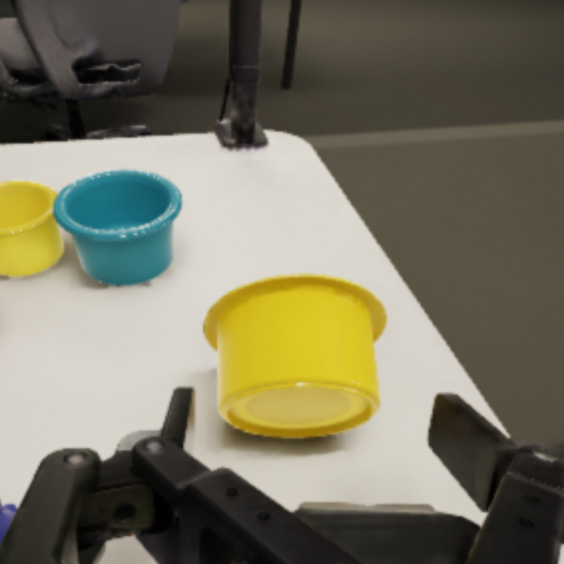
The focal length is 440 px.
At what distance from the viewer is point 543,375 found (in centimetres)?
109.9

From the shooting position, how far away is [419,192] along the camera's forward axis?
66.86 inches

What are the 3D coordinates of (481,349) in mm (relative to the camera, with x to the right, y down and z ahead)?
(479, 179, 1139)

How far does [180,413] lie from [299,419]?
0.090 meters

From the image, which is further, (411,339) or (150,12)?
(150,12)

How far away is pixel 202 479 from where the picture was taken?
85 millimetres

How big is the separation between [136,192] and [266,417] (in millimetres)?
194

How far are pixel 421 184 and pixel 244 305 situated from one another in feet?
5.495

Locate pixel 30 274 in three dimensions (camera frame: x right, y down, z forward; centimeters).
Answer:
(-17.1, -0.5, 27.7)

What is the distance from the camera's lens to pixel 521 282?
1.364 metres

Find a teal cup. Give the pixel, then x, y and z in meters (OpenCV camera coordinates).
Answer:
(132, 250), at (-0.094, -0.018, 0.264)

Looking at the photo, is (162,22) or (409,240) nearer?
(162,22)

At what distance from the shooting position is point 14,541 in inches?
2.67

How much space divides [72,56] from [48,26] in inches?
3.08

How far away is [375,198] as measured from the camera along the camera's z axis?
1.637 m

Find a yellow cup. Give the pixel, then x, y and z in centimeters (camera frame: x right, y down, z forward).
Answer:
(311, 331), at (1.0, 2.1, 17.3)

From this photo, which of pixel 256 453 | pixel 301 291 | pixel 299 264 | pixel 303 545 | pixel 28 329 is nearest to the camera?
pixel 303 545

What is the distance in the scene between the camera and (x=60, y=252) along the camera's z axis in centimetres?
29.3

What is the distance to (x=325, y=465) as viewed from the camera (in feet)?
0.681
